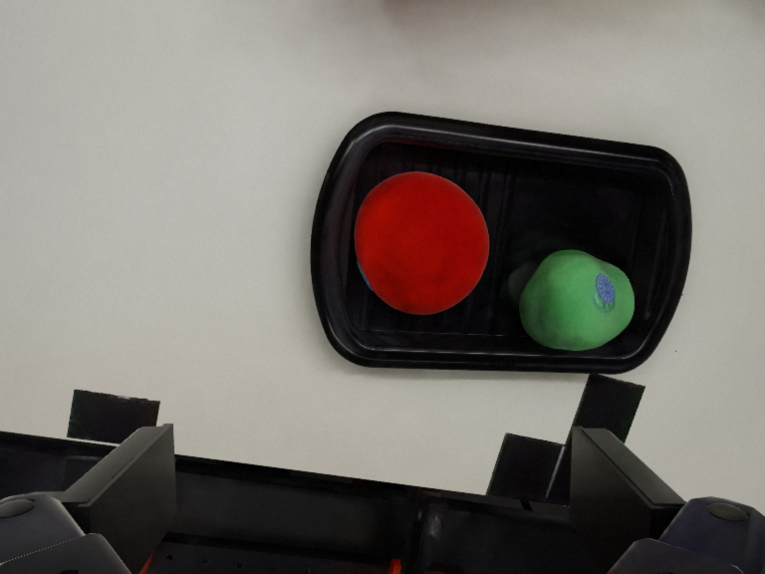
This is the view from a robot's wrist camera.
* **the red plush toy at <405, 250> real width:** 7.5 centimetres
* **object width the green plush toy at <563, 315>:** 6.8 centimetres
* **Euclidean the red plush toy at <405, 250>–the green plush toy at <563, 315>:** 11.2 centimetres
